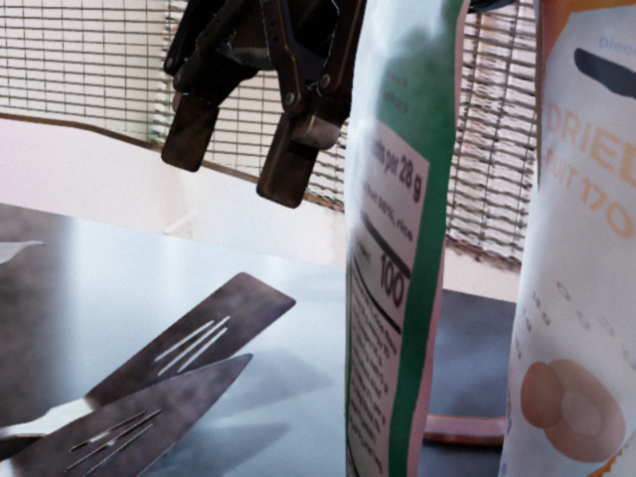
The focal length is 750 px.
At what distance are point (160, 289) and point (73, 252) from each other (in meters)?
0.116

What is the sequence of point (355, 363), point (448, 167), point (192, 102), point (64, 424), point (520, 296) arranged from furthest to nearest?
point (192, 102) → point (64, 424) → point (520, 296) → point (355, 363) → point (448, 167)

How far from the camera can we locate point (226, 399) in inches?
14.17

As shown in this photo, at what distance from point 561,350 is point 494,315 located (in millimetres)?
243

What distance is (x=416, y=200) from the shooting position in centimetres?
14.4

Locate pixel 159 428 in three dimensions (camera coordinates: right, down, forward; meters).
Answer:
(-0.060, 0.072, 0.284)

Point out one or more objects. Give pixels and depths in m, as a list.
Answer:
- green white snack pouch (395, 410): 0.155 m
- pointed cake server (180, 393): 0.300 m
- silver slotted turner (239, 294): 0.368 m

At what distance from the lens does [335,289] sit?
530mm

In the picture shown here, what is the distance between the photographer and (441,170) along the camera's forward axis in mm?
134

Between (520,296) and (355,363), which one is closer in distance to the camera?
(355,363)

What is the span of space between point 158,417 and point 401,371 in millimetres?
165

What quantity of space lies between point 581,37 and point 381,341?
15.1 centimetres

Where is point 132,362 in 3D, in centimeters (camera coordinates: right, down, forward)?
(-8.9, 5.9, 36.0)

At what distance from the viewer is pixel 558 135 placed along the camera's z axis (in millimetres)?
272

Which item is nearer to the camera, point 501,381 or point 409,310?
point 409,310

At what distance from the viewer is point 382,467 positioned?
6.54 inches

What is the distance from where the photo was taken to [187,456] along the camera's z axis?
1.015 ft

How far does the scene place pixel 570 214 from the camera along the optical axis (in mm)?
256
